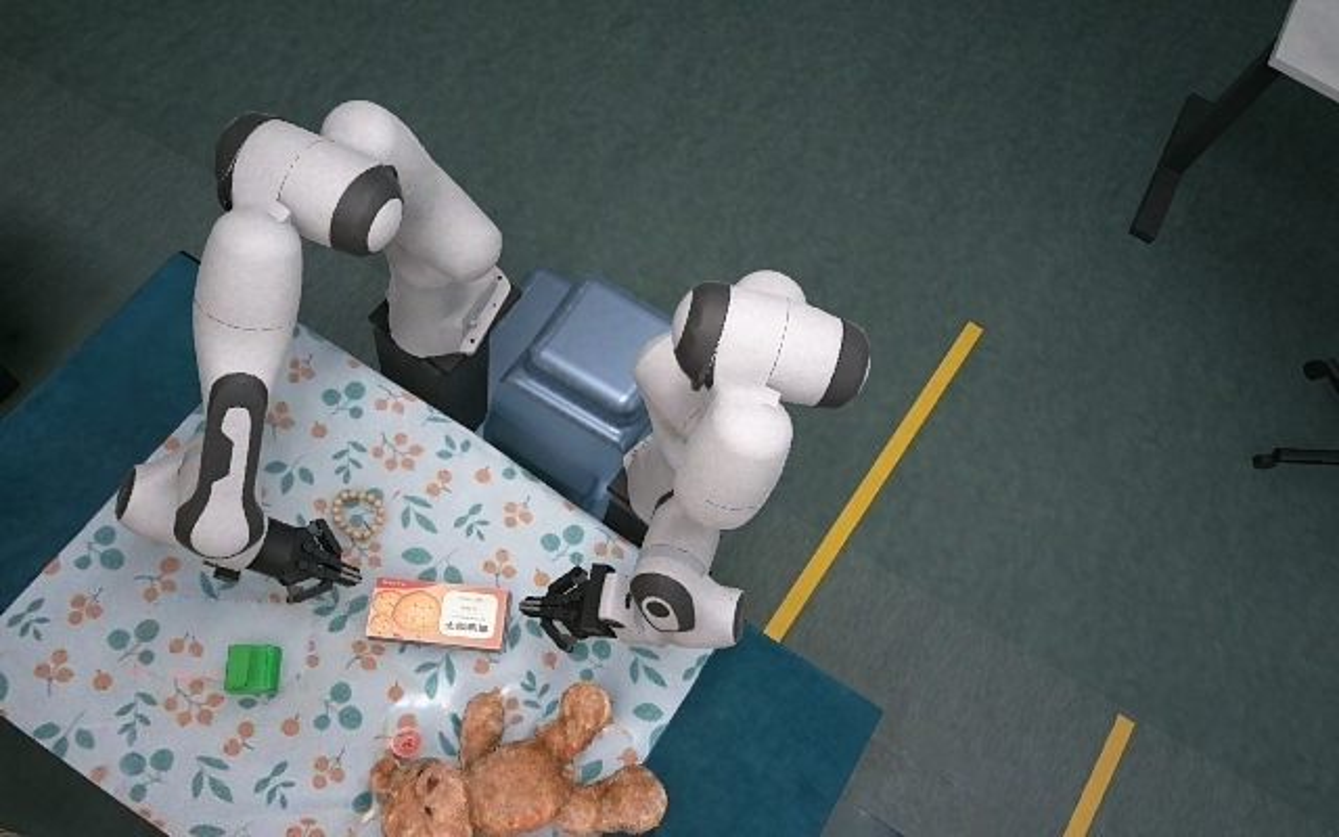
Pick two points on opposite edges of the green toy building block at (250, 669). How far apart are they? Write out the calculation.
True span ≈ 7.3 cm
Edge pixels: (225, 669), (279, 669)
Apparent span = 279 - 225 = 54 px
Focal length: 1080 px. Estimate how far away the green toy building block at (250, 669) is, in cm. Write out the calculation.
Distance = focal length · true span / apparent span = 1080 · 7.3 / 54 = 146.0 cm
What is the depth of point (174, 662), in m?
1.577
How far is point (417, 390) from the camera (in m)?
1.943
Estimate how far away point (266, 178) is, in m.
1.173
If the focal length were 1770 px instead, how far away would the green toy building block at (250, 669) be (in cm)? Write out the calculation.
Distance = focal length · true span / apparent span = 1770 · 7.3 / 54 = 239.3 cm
